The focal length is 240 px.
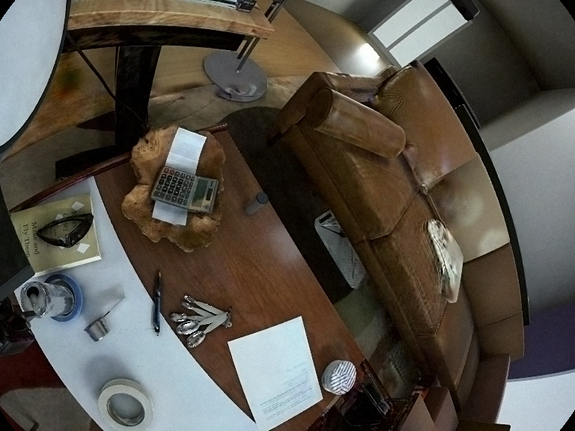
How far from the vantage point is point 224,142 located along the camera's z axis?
2.125 ft

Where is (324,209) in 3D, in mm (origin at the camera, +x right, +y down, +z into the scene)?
(214, -32, 1371)

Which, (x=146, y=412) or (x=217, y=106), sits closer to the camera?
(x=146, y=412)

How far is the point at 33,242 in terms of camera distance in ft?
0.912

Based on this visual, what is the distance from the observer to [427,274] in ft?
3.499

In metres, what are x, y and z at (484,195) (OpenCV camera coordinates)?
(1.174, -0.118, 1.083)

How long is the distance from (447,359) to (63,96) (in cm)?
252.4

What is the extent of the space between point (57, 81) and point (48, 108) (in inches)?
7.64

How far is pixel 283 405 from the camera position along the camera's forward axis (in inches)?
19.08

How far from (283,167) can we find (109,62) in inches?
47.56

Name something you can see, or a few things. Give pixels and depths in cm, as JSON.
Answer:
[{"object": "white paper slip", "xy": [186, 140], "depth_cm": 53.9}, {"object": "white paper sheet", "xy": [281, 360], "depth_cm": 53.3}, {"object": "grey calculator", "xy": [198, 188], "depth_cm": 51.9}, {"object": "wooden dish", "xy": [136, 207], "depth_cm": 43.3}, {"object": "speckled cylinder", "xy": [55, 295], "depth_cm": 23.4}, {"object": "bolster cushion", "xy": [378, 130], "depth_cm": 88.5}]

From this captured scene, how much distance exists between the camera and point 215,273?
20.57 inches

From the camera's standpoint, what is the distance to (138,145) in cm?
45.5

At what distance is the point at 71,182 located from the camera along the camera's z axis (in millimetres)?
376

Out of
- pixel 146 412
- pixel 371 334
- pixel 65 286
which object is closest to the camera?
pixel 146 412

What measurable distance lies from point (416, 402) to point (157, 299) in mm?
850

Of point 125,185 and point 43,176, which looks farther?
point 43,176

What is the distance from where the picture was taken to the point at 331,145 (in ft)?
3.250
